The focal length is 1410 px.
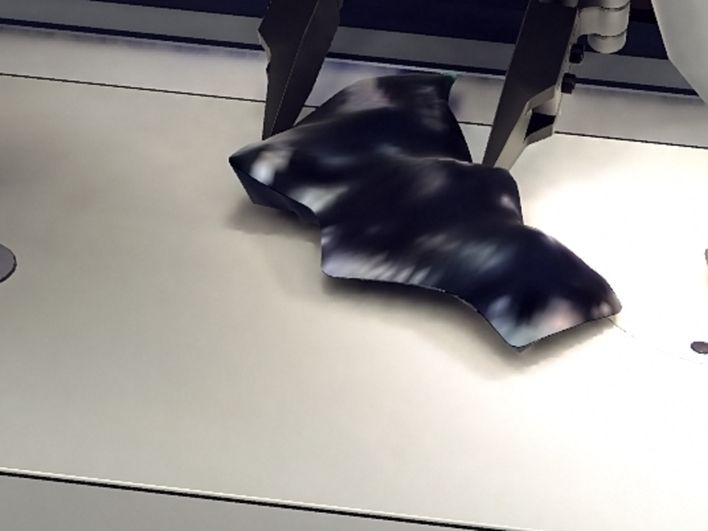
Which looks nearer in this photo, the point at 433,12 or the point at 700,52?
the point at 700,52

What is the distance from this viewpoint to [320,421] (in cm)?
25.8

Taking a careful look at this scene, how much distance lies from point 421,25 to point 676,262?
6.07 inches

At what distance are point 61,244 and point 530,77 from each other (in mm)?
118

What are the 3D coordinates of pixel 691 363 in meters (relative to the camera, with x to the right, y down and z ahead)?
(0.068, 0.020, 0.285)

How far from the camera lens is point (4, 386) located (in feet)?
0.855

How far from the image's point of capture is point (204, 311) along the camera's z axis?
289 millimetres

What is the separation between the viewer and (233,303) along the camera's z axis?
293 millimetres

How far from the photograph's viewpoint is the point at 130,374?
0.877 feet

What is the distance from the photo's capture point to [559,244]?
30.4 cm

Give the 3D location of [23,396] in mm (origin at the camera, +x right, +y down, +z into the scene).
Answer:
(-60, 24, 258)

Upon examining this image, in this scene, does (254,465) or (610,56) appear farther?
(610,56)

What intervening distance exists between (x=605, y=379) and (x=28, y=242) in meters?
0.127

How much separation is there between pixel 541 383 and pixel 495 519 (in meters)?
0.044

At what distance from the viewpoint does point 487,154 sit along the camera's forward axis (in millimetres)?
333

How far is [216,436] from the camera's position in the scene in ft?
0.826

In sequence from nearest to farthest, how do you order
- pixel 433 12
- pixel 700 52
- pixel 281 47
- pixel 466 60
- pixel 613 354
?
1. pixel 700 52
2. pixel 613 354
3. pixel 281 47
4. pixel 466 60
5. pixel 433 12

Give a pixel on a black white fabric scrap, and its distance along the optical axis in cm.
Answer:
(383,134), 34.5 cm
